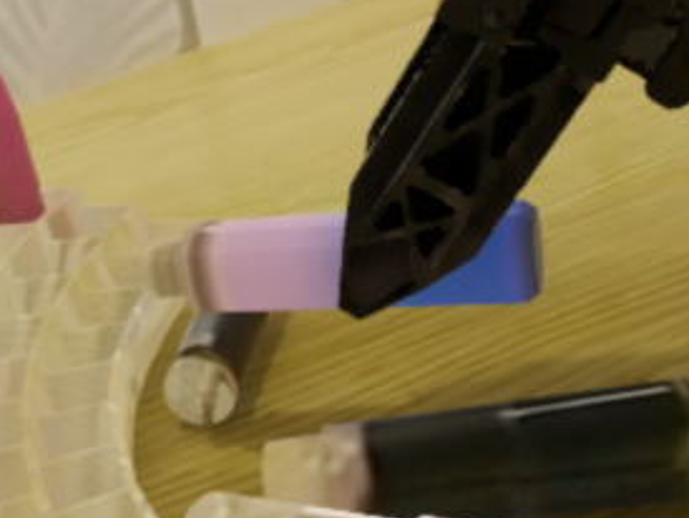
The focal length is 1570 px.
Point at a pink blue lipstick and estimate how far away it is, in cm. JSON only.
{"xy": [292, 247], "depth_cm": 33.5}
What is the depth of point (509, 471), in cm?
30.2
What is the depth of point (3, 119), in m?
0.451
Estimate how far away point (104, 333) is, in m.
0.406
